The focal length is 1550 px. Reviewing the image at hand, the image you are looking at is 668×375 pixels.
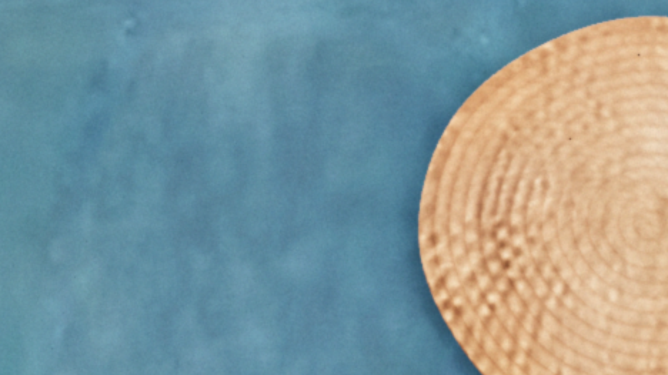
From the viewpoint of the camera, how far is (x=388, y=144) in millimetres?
531

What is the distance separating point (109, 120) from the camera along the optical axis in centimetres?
55.1

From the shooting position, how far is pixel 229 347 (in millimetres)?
508

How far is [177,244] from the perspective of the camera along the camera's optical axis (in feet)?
1.727

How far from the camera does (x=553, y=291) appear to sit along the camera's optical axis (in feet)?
1.617

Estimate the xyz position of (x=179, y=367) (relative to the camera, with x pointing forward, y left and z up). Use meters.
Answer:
(0.507, 0.050, -0.058)

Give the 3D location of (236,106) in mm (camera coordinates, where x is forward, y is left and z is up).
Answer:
(546, 34, 28)

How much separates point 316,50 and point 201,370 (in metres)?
0.122

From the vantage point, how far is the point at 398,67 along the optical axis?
543mm

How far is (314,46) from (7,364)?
151 millimetres

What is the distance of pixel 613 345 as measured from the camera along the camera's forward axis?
482mm

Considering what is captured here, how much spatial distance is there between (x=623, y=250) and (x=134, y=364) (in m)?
0.163

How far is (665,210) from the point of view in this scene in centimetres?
49.9

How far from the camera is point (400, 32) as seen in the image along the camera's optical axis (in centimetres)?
54.9

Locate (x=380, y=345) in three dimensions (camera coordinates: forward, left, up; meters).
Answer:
(0.500, -0.015, -0.051)
